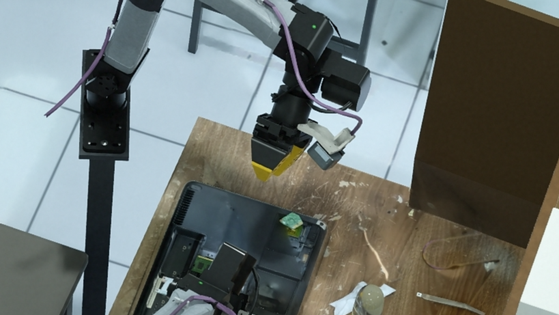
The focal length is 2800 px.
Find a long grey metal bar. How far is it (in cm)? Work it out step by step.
Location: (462, 305)
Edge pixels: (417, 293), (483, 312)
Apparent size = sqrt((483 - 417)**2 + (312 - 293)**2) = 69 px
Physical size ~ 10.9 cm
Depth = focal length * physical size / apparent size = 2800 * 10.9 / 69 = 442.3 cm
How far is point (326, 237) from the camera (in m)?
4.445
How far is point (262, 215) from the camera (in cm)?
441.8
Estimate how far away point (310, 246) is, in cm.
439.9
